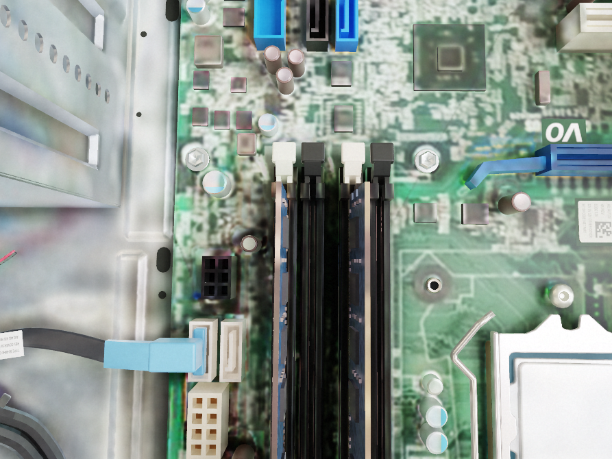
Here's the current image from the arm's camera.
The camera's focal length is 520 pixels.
1. please estimate depth for point column 551, row 305
roughly 6.3 in
2. From this vantage point, how far off is point column 158, row 375?
roughly 6.7 in
3. In terms of distance from the camera, does the ram at pixel column 363, row 362 exceed point column 264, row 96? Reply YES or NO.
NO
